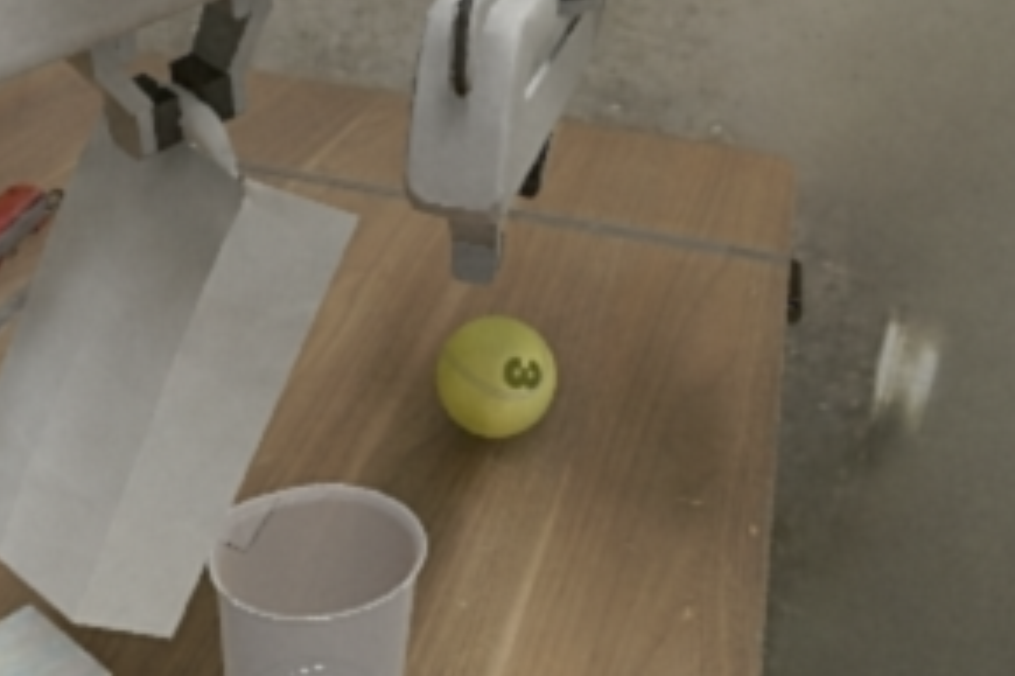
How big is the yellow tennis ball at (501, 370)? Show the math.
Real size ~ 6.4 cm
Opposite edges: (455, 418), (538, 334)
Apparent size = sqrt((538 - 455)**2 + (418 - 334)**2) = 118 px
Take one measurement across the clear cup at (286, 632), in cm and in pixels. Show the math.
Real size ~ 7.0 cm
Opposite edges: (221, 623), (405, 650)
Apparent size = sqrt((405 - 221)**2 + (650 - 623)**2) = 186 px
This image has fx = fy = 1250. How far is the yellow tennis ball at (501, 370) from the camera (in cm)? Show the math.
Depth = focal length * real size / apparent size = 1250 * 6.4 / 118 = 67.8 cm
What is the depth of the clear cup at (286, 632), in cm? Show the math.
Depth = focal length * real size / apparent size = 1250 * 7.0 / 186 = 47.0 cm
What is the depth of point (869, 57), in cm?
108.4
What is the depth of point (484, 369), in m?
0.67
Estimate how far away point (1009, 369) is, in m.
1.15
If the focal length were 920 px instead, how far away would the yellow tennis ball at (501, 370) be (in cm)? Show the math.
Depth = focal length * real size / apparent size = 920 * 6.4 / 118 = 49.9 cm
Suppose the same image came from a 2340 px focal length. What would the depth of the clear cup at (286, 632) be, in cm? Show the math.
Depth = focal length * real size / apparent size = 2340 * 7.0 / 186 = 88.1 cm
